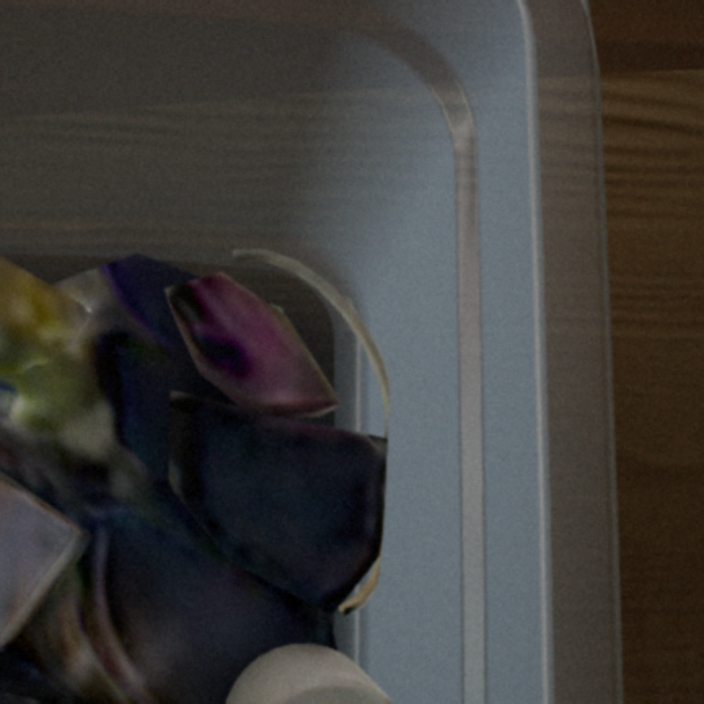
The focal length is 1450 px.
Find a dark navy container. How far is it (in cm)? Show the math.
Location: (333, 488)
Opposite edges: (169, 427), (387, 437)
Span in the image = sqrt((387 - 169)^2 + (437 - 427)^2) = 218 px
Physical span ≈ 5.7 cm
Depth = focal length * physical span / span in the image = 1450 * 5.7 / 218 = 37.9 cm
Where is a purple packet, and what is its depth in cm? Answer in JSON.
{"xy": [253, 364], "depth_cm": 38.0}
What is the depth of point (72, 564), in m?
0.385
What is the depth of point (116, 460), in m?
0.397
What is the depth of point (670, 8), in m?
0.931
